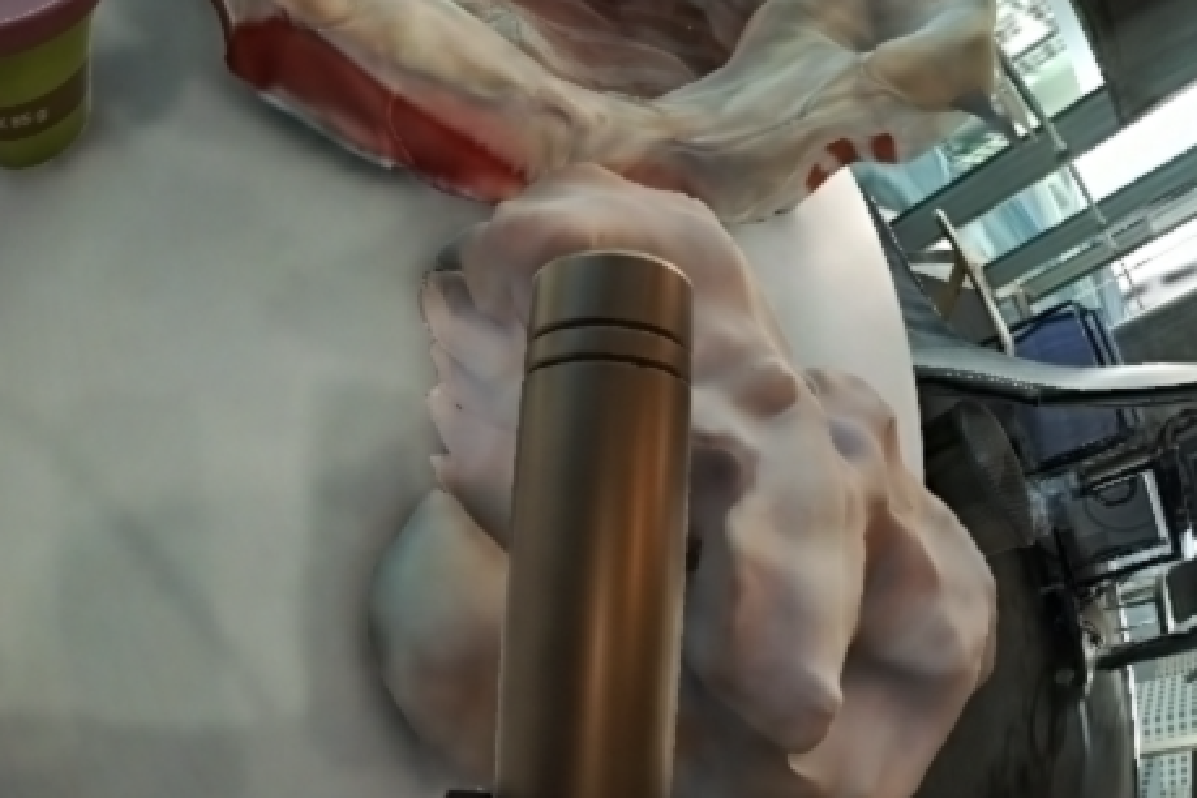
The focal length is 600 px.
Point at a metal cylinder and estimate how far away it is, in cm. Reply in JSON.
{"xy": [582, 473], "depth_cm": 7.5}
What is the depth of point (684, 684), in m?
0.127
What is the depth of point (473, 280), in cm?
15.9
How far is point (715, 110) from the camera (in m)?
0.189
